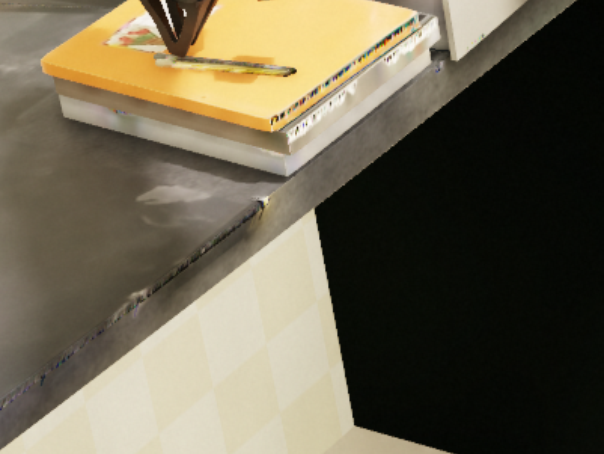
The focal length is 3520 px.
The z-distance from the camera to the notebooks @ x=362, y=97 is 2.86 metres.
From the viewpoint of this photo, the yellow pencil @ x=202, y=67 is 2.88 metres away.
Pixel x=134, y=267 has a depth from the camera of 2.74 metres.
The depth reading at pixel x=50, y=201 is 2.86 metres.
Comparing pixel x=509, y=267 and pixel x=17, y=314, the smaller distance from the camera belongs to pixel x=17, y=314.
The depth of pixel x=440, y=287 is 3.85 metres.
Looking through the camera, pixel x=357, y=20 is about 2.91 metres away.
